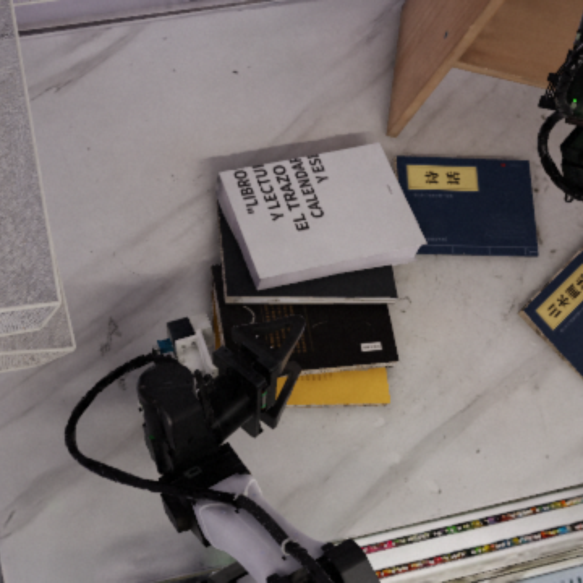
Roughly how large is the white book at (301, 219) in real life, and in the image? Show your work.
Actual span ≈ 21.8 cm
Edges: (233, 232), (406, 200)
Span in pixels = √((406 - 233)² + (232 - 200)²) = 176 px
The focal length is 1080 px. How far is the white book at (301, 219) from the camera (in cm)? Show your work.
Depth = focal length × actual span / span in pixels = 1080 × 21.8 / 176 = 133.8 cm
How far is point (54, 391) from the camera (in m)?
1.260
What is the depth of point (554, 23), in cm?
124.9
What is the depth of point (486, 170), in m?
1.410
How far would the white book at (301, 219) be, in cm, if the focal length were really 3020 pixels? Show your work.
Depth = focal length × actual span / span in pixels = 3020 × 21.8 / 176 = 374.1 cm
